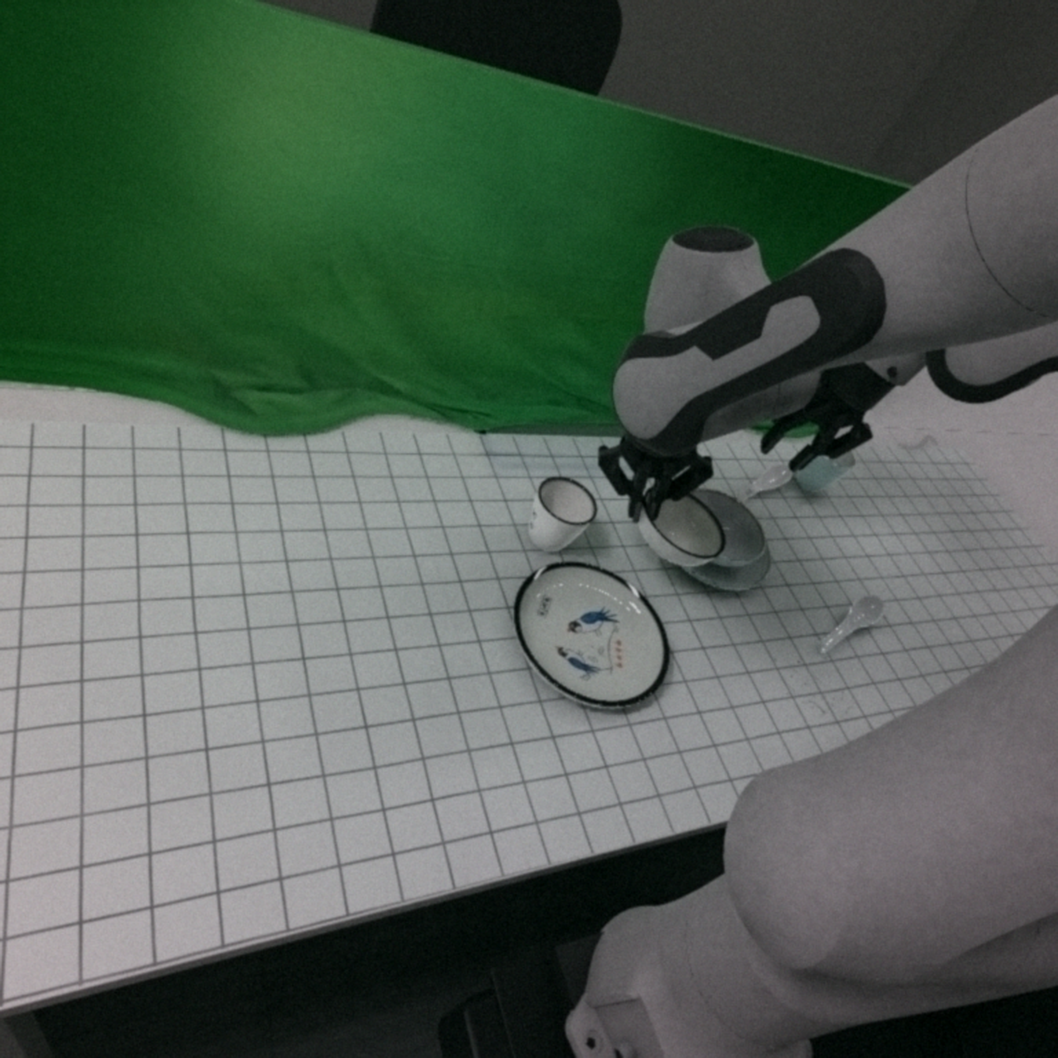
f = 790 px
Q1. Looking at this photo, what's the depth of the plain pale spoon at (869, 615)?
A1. Roughly 108.5 cm

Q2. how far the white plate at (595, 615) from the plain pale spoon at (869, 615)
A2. Roughly 42.6 cm

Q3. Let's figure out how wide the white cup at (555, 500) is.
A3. Roughly 9.1 cm

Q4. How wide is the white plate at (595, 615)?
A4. Roughly 18.8 cm

